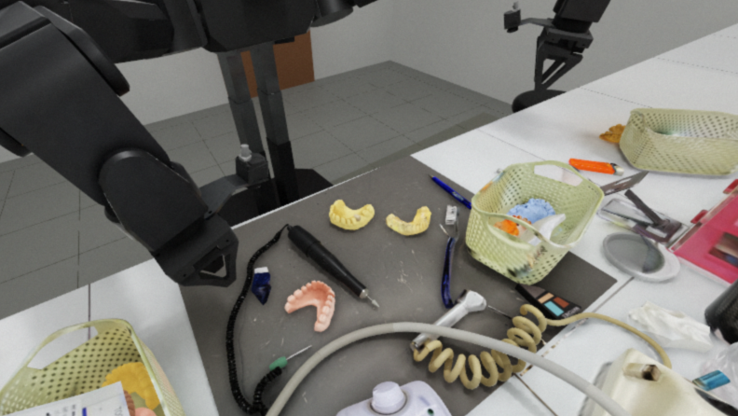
depth of the green mesh basket at (677,147)
No need to be exact. Answer: approx. 61 centimetres
Work out how much farther the spot at pixel (258,326) lies from the camera than the black coiled cord at (258,392) does. No need to be exact. Answer: approx. 7 centimetres
Camera-wise, the orange lighter at (594,164) or the spot at pixel (298,395), which is closer? Answer: the spot at pixel (298,395)
What distance separates the spot at pixel (192,277) from the camera? No need to be exact. Answer: approx. 28 centimetres
